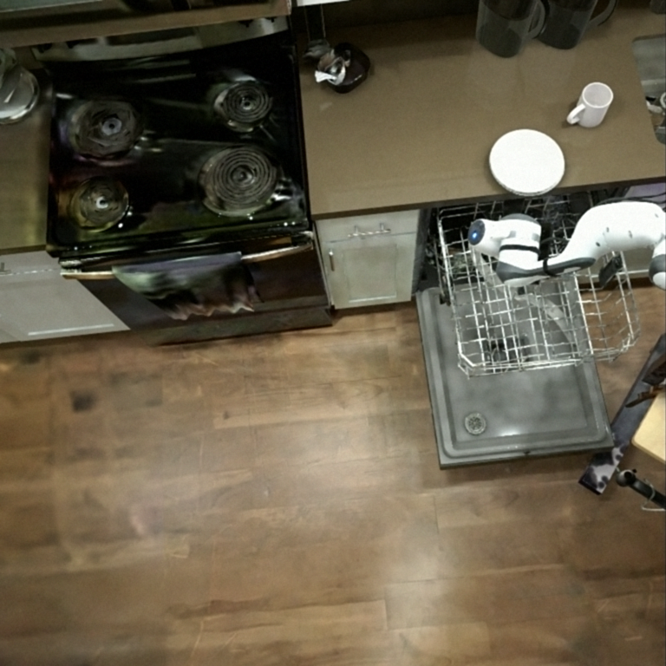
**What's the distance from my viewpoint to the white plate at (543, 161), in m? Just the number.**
1.99

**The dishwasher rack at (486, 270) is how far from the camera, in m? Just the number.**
2.30

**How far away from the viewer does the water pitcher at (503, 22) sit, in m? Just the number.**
2.01

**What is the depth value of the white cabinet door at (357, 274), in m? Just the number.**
2.49

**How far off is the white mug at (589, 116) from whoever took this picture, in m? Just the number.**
2.00

